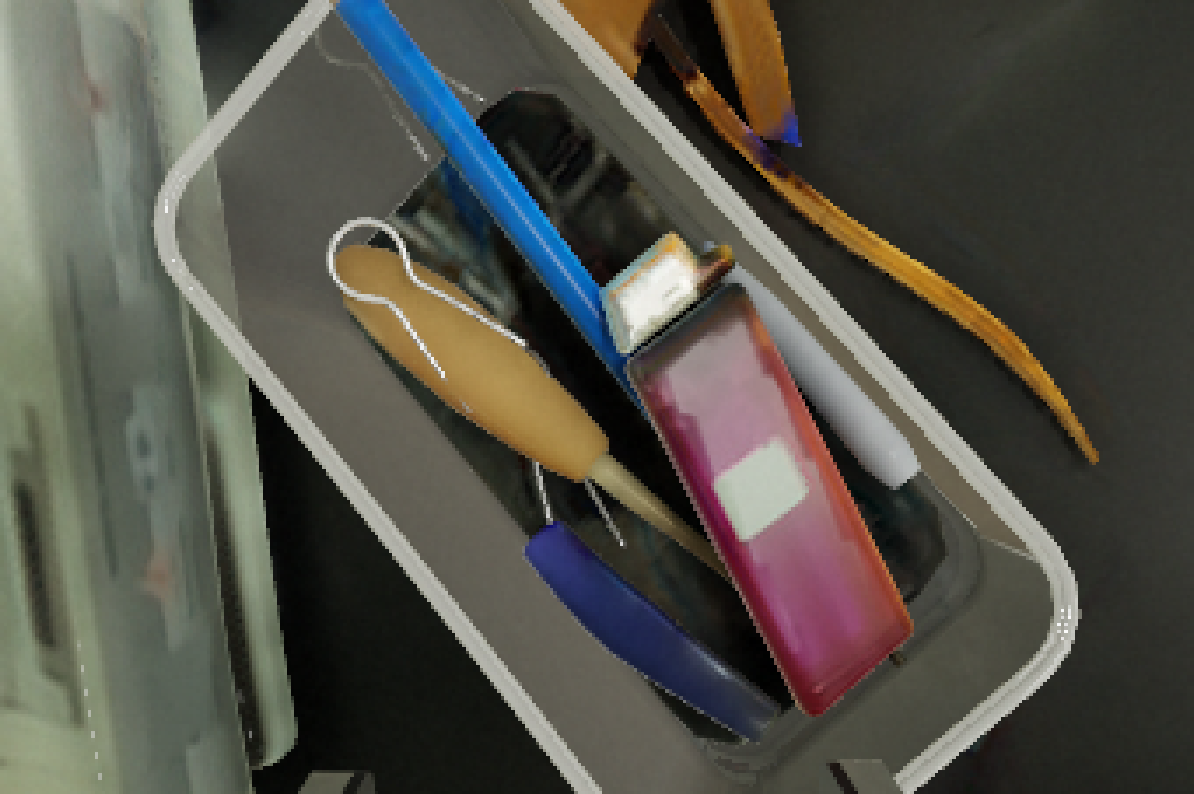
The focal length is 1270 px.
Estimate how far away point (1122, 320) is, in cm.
23.2
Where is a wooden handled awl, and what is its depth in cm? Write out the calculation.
Pixel: (579, 449)
Edges: (511, 447), (559, 383)
Span in the image = √((559 − 511)² + (447 − 383)²) = 80 px
Physical span ≈ 1.5 cm
Distance = focal length × physical span / span in the image = 1270 × 1.5 / 80 = 23.8 cm
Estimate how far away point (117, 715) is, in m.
0.204
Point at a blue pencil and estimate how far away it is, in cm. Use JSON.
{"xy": [376, 26], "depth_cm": 20.1}
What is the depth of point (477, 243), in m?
0.242
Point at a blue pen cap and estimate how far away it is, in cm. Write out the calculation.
Pixel: (635, 613)
Edges: (531, 539), (762, 736)
Span in the image = √((762 − 531)² + (736 − 539)²) = 304 px
Physical span ≈ 5.5 cm
Distance = focal length × physical span / span in the image = 1270 × 5.5 / 304 = 23.0 cm
